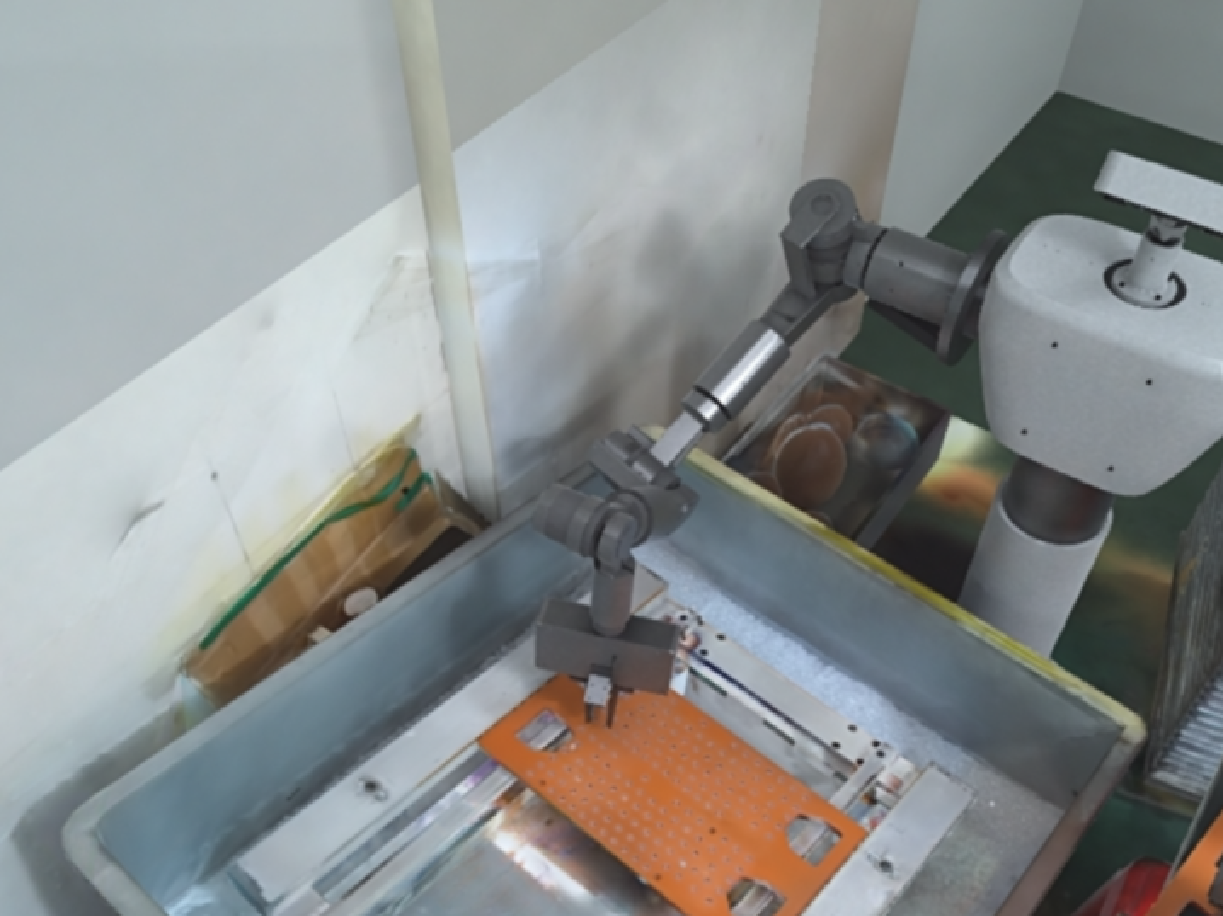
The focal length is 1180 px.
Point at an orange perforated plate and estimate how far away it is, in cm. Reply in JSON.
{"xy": [634, 785], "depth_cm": 147.9}
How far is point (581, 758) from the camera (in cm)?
150.0
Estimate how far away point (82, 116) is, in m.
1.066
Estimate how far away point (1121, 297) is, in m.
1.334
